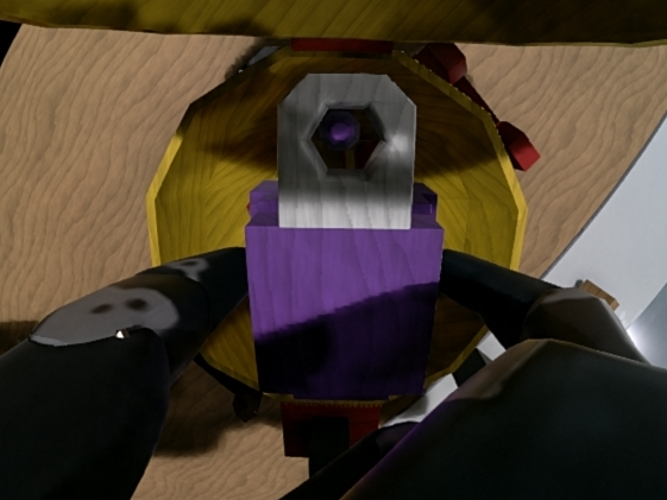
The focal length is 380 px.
the spot at pixel (299, 207) further than 1 inch from cam
(Y/N)
=> Y
Estimate, in the real 3D scene, the distance from the spot at pixel (145, 96) to the spot at pixel (271, 354).
=> roughly 4.8 inches
Figure out whether the spot at pixel (448, 230) or the spot at pixel (266, 473) is nearer the camera.
=> the spot at pixel (448, 230)
Checking: how far is the spot at pixel (271, 354) from my camera right now?
=> roughly 2.8 inches
Can you tell if the spot at pixel (429, 32) is closer to the camera than the spot at pixel (145, 96)? (Y/N)
=> Y
In this picture, how far from the camera is the spot at pixel (221, 260)?
=> roughly 3.2 inches
